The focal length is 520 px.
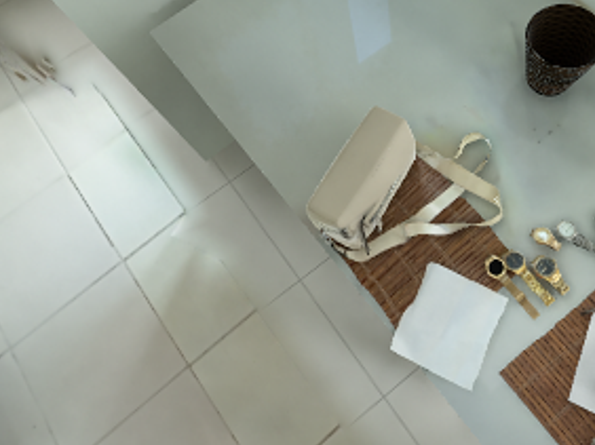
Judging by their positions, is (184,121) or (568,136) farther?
(184,121)

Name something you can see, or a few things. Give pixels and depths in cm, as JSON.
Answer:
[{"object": "dark brown woven basket", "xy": [558, 57], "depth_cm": 121.5}, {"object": "brown bamboo mat", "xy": [570, 422], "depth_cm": 101.4}, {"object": "beige handbag", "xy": [353, 205], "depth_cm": 106.3}]

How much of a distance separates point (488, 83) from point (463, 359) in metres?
0.68

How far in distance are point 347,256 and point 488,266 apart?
31.3 cm

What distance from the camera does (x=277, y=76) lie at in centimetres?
139.6

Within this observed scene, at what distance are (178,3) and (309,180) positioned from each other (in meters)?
0.74

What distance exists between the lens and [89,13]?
1.46 metres

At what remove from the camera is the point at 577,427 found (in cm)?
100.9

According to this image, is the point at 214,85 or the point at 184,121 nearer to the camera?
the point at 214,85

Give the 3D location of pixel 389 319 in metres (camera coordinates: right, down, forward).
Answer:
(0.209, 0.208, 1.154)

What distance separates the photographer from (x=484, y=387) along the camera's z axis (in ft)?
3.52

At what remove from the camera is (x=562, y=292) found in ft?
3.52

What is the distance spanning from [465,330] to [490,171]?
376 mm

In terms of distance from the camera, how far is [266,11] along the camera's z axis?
146.7cm

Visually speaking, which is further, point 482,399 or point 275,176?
point 275,176

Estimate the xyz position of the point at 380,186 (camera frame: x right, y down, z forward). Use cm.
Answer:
(18.3, -8.0, 109.5)

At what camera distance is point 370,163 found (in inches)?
42.26

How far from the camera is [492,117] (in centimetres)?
123.1
